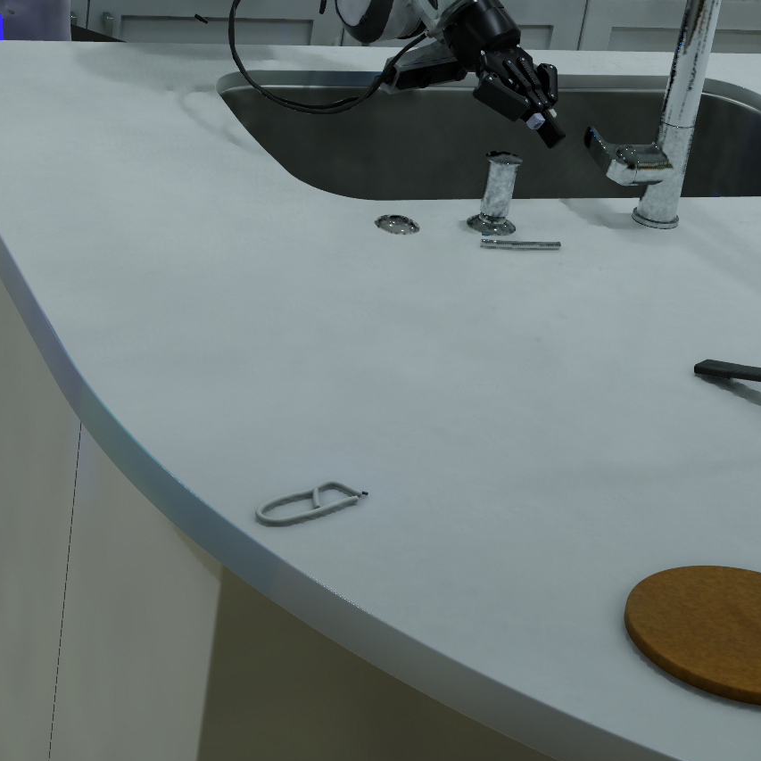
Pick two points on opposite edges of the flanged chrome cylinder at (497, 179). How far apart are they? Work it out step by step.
Physical size ≈ 6.8 cm
Edge pixels: (488, 215), (505, 151)
Apparent size = √((505 - 488)² + (215 - 151)²) = 66 px
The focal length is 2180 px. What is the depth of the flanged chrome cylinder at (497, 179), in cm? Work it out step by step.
Distance = focal length · physical size / apparent size = 2180 · 6.8 / 66 = 224.6 cm
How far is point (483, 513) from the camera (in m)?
1.717
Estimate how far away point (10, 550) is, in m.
2.472
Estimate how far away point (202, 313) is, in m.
1.979
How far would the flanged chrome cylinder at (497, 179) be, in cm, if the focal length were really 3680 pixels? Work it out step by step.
Distance = focal length · physical size / apparent size = 3680 · 6.8 / 66 = 379.2 cm
